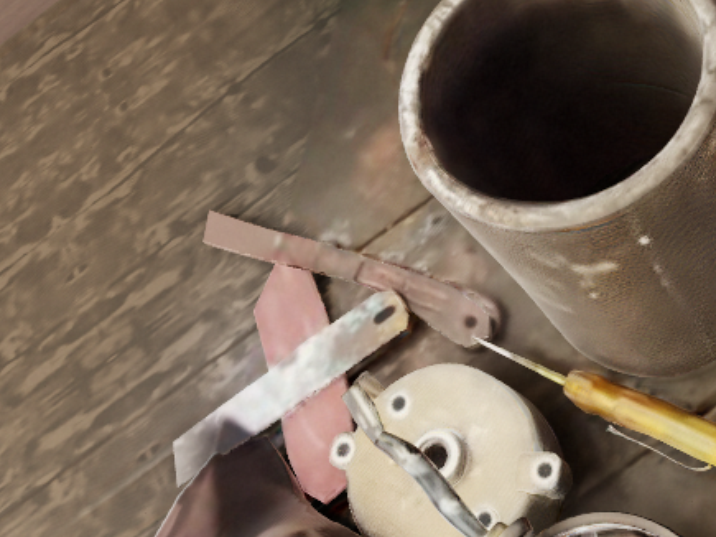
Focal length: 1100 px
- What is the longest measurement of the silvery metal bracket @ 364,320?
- It measures roughly 12.4 centimeters.
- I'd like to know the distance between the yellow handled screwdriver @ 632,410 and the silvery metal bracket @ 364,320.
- About 13.7 centimeters, straight-line.
